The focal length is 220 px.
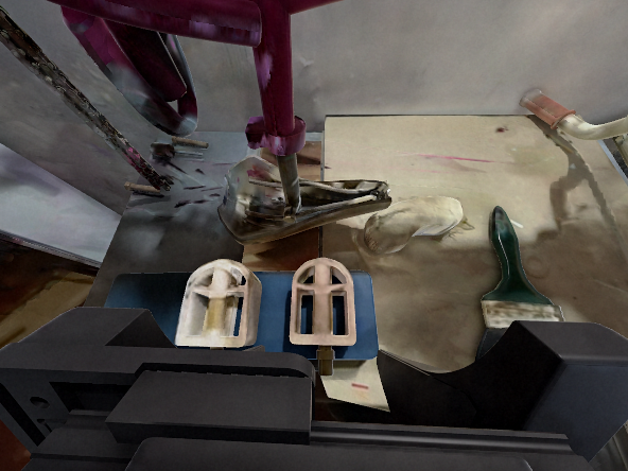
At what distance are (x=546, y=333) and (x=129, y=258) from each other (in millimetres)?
442

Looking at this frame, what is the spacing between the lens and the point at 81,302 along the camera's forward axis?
0.984m

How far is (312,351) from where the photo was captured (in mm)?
219

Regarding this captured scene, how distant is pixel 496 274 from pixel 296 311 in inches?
11.48

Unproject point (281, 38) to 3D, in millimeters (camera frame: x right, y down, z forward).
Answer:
(-20, -120, 136)

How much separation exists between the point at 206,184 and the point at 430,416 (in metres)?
0.419

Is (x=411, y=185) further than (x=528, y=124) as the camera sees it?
No

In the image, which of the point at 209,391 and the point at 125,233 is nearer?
the point at 209,391

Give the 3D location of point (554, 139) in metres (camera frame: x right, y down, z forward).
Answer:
(0.431, -0.172, 0.408)

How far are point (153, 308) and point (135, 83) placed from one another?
0.693 ft

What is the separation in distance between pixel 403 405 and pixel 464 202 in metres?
0.348

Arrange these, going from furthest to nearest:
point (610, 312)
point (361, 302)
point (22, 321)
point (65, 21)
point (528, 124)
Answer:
point (22, 321), point (528, 124), point (610, 312), point (361, 302), point (65, 21)

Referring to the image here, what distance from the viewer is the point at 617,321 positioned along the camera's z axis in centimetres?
28.5

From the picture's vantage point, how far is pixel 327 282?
0.696 feet

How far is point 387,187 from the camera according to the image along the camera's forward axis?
0.877ft

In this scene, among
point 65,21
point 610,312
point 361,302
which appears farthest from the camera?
point 610,312

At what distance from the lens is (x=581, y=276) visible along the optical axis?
309 mm

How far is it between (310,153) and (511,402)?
39.2 centimetres

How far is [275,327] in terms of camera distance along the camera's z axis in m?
0.229

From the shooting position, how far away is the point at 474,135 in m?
0.416

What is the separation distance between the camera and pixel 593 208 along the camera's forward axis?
35.1cm

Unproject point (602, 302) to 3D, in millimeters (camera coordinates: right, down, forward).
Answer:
(375, 88, 295)

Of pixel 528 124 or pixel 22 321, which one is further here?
pixel 22 321
